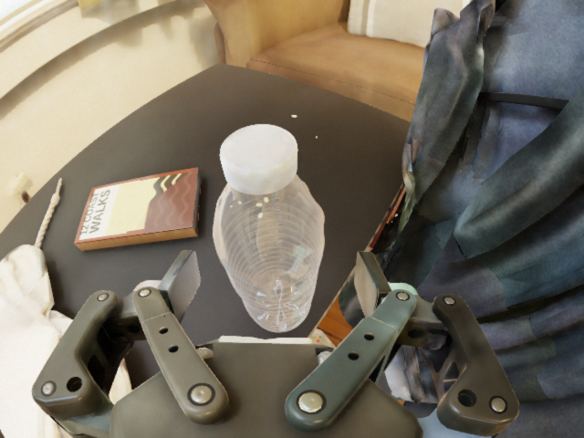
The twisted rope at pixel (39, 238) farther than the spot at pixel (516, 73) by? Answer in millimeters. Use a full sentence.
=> How much farther the twisted rope at pixel (39, 238) is than the spot at pixel (516, 73) from the camera: 137 millimetres.
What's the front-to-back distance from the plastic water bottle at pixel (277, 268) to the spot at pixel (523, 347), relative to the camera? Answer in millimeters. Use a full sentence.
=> The depth gap between the plastic water bottle at pixel (277, 268) and the farther spot at pixel (523, 347) is 39 millimetres.
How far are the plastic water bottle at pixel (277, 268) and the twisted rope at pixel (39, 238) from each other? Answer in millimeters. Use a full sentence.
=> The segment joining the plastic water bottle at pixel (277, 268) and the twisted rope at pixel (39, 238) has a length of 433 millimetres.
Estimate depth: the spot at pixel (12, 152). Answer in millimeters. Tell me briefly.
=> The depth of the spot at pixel (12, 152) is 469 millimetres.
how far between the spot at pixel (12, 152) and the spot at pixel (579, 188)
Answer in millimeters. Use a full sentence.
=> The 3D distance between the spot at pixel (12, 152) and the spot at pixel (579, 188) comes to 1109 millimetres.
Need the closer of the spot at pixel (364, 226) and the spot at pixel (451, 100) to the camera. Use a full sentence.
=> Looking at the spot at pixel (364, 226) and the spot at pixel (451, 100), the camera sits closer to the spot at pixel (451, 100).
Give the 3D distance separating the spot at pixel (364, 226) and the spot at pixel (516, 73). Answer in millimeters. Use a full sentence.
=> From the spot at pixel (364, 226) to the spot at pixel (516, 73) it is 241 millimetres.
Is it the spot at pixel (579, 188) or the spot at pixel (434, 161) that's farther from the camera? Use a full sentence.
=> When the spot at pixel (579, 188) and the spot at pixel (434, 161) are compared by camera distance, the farther is the spot at pixel (434, 161).
